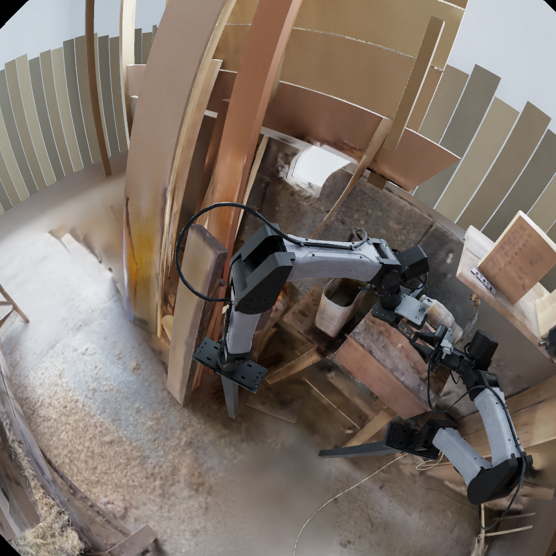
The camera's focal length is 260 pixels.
1. Out of the pale wood strip @ x=200, y=84 and the point at x=514, y=284, which is closer in?
A) the point at x=514, y=284 B) the pale wood strip @ x=200, y=84
A) the point at x=514, y=284
2. depth check: the point at x=386, y=260 vs the long reddish beam @ x=245, y=105, which is farther
A) the point at x=386, y=260 B) the long reddish beam @ x=245, y=105
B) the long reddish beam @ x=245, y=105
3. Could you figure out which of the narrow wooden strip @ x=386, y=123 and the point at x=156, y=185 is farther away?
A) the narrow wooden strip @ x=386, y=123 B) the point at x=156, y=185
B) the point at x=156, y=185
4. Is the point at x=168, y=246 farther from the camera than the point at x=406, y=53?
A) No B) Yes
B) Yes
